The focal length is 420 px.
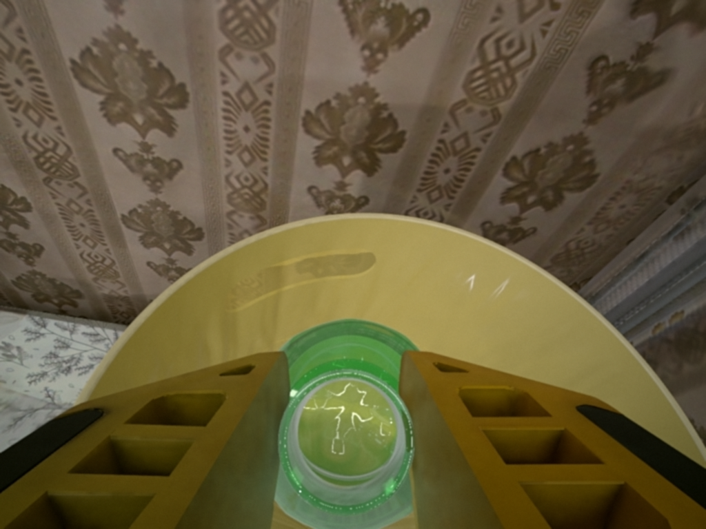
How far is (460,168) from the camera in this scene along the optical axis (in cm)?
29.6

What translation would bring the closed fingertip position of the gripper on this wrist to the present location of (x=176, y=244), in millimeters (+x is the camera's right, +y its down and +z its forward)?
(-159, -41, 292)

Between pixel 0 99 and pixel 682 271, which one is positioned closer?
pixel 0 99

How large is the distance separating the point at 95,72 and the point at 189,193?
0.101 m

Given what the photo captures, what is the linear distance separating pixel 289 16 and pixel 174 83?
86 mm

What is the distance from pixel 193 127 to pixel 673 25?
28.3 cm

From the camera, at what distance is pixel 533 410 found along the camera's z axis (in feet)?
0.200

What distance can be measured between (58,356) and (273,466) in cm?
46.5

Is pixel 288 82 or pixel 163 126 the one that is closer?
pixel 288 82

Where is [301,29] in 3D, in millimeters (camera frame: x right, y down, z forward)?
(-28, -128, 228)

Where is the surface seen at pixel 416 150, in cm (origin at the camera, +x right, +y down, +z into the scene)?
(4.4, -7.8, 28.7)

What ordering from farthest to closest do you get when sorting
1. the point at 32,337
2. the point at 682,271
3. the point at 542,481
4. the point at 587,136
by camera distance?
the point at 32,337 → the point at 682,271 → the point at 587,136 → the point at 542,481

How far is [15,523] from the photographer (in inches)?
1.47

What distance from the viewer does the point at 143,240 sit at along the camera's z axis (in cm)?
37.9

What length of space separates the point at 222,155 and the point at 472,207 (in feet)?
0.626

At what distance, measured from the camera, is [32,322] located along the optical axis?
1.475 feet

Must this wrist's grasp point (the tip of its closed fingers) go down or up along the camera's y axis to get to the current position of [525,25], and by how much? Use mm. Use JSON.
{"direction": "up", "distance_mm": 148}

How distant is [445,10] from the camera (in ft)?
0.711

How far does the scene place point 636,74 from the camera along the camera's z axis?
0.238 meters

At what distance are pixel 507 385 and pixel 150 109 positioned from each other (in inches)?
11.26

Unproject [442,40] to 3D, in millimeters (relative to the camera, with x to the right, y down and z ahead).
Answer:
(49, -122, 229)

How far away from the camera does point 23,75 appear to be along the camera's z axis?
25.9 centimetres

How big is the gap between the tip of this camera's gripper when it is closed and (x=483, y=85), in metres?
0.218

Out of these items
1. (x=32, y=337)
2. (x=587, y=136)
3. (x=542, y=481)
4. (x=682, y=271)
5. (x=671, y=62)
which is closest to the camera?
(x=542, y=481)

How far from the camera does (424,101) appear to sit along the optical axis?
25.8 cm

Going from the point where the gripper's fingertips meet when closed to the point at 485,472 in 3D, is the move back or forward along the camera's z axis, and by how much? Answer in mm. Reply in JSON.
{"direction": "back", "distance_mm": 45}

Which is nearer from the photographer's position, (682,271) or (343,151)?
(343,151)
